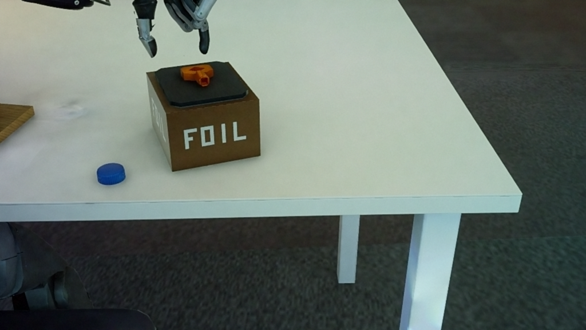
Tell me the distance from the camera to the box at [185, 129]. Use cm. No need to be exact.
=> 70 cm
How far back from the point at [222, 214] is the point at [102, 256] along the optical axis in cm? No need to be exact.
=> 109 cm
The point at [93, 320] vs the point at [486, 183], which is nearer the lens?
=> The point at [486, 183]
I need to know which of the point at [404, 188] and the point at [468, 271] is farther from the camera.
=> The point at [468, 271]
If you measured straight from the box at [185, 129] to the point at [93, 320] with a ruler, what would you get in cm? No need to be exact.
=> 32 cm
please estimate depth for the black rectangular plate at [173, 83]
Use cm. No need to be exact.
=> 74 cm
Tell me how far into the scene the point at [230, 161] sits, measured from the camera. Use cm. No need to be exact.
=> 75 cm
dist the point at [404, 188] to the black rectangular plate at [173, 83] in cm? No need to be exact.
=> 30 cm
